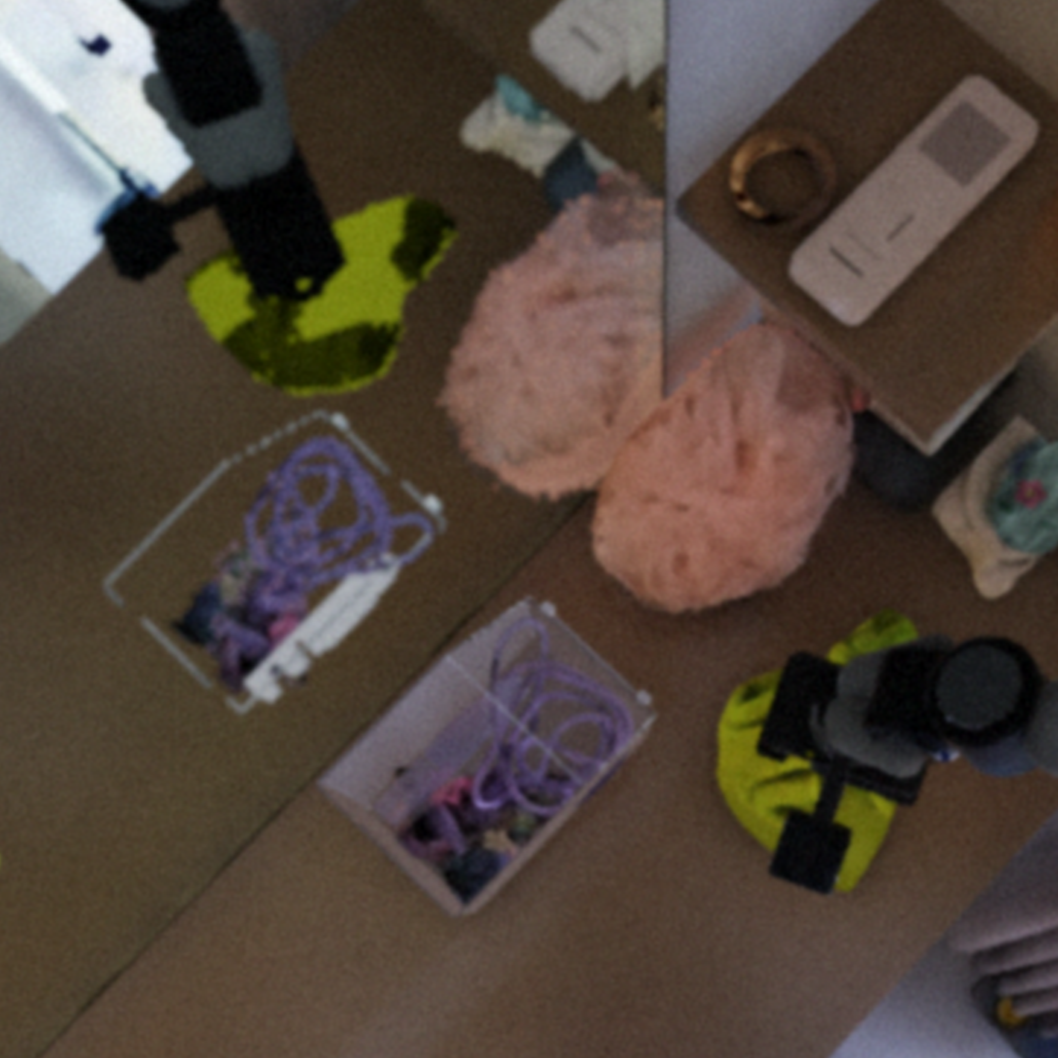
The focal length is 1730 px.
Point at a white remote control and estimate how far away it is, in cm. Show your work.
Location: (887, 235)
Endpoints: (815, 300), (1010, 99)
Size in the image = √((1010 − 815)² + (300 − 99)²) = 280 px
True size ≈ 16.2 cm
Depth = focal length × true size ÷ size in the image = 1730 × 16.2 ÷ 280 = 100.1 cm
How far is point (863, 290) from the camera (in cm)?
95.3
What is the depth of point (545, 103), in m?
0.767
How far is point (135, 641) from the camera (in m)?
0.836
